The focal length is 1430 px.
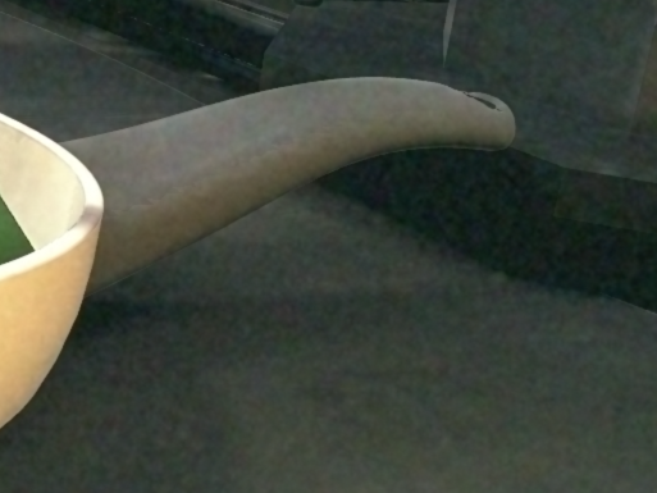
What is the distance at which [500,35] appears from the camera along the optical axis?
12.19 inches

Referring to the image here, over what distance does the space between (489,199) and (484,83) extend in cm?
2.8

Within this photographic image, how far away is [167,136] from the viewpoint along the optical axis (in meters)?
0.21

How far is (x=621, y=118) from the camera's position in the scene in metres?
0.29

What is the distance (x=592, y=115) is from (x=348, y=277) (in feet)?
0.24

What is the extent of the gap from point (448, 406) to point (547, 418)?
1.4 cm

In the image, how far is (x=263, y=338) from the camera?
0.22m

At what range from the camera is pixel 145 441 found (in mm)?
178

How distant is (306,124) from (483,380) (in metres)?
0.05

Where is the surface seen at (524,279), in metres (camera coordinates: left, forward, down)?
(-0.036, 0.268, 0.006)

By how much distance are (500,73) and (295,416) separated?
0.14 meters

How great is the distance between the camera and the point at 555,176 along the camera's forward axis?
0.25 metres

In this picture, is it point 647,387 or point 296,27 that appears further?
point 296,27

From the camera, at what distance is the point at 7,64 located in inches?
14.73

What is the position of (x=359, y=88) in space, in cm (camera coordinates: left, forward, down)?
(-0.5, 22.5, -2.5)

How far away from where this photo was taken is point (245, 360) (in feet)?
0.68

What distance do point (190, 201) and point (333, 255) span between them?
69 millimetres

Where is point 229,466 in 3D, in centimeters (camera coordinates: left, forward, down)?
(1.2, 17.5, 2.7)

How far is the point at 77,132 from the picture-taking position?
12.51 inches
